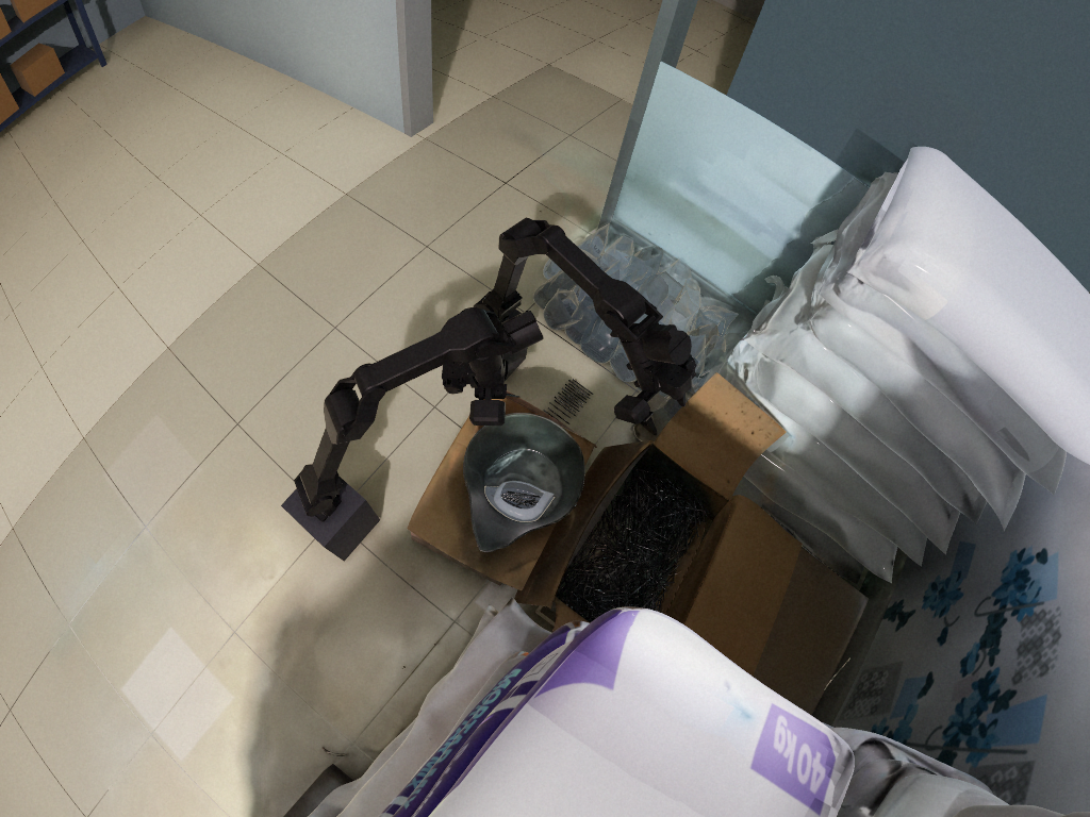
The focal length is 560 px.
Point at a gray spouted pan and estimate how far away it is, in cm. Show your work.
Location: (522, 447)
Opposite edges: (469, 498), (578, 445)
Size in the image = √((578 − 469)² + (498 − 445)²) = 121 px
True size ≈ 25.1 cm
Depth = focal length × true size ÷ size in the image = 560 × 25.1 ÷ 121 = 116.2 cm
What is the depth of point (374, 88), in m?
1.819
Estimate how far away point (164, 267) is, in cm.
157.2
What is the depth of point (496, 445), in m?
1.201
